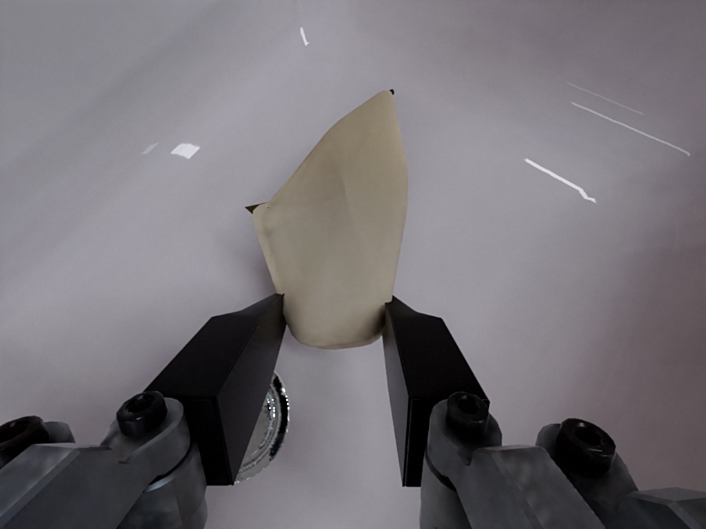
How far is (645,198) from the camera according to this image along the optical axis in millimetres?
174

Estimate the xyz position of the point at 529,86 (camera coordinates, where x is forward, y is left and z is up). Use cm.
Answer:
(17.9, -10.8, 10.9)

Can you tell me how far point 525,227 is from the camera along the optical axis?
7.26 inches

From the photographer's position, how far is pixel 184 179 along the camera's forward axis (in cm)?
19.0

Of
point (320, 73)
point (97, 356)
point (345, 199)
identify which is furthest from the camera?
point (320, 73)

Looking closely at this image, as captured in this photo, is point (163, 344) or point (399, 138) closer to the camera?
point (399, 138)

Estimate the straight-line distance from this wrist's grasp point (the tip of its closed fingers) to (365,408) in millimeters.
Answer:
85

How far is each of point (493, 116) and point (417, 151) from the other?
53 mm

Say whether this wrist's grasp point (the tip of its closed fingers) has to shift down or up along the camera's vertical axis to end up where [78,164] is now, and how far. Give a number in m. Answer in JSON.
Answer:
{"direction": "up", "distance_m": 0.064}

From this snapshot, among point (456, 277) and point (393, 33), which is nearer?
point (456, 277)

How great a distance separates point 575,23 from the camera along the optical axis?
0.500ft

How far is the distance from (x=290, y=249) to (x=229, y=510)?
140 mm

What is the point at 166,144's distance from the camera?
0.596 feet

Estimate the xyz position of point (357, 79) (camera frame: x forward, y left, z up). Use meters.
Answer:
(0.213, -0.003, 0.135)

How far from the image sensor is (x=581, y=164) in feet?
0.600

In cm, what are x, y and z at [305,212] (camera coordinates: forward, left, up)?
(10.6, 1.7, 1.9)

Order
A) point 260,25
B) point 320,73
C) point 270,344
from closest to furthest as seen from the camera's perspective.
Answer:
point 270,344 < point 260,25 < point 320,73

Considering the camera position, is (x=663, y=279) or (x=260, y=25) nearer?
(x=663, y=279)

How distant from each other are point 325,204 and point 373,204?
0.017m

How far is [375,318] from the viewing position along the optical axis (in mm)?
82

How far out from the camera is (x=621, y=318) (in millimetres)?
155

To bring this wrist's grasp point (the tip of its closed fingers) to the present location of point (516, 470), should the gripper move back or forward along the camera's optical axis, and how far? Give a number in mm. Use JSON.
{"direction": "back", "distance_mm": 80}

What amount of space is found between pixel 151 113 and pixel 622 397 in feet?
0.938

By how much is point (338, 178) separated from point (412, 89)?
5.54 inches

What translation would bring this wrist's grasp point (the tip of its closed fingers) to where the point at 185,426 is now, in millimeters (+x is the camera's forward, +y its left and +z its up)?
(-64, 17, -13)

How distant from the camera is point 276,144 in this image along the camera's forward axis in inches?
7.91

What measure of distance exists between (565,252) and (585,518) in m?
0.194
